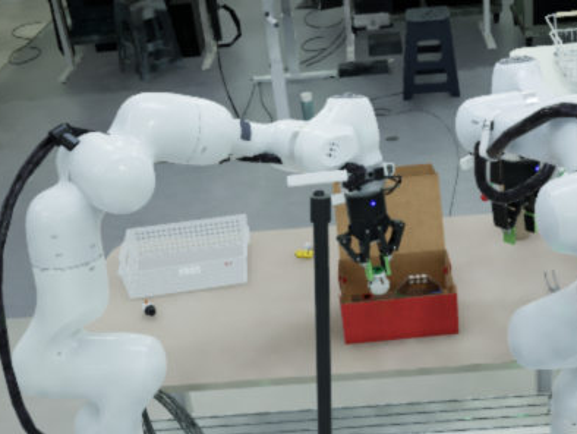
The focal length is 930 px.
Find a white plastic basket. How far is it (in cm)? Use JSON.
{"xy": [194, 274], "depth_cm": 207.7}
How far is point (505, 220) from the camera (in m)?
1.721
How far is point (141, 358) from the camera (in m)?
1.480
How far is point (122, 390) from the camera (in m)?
1.488
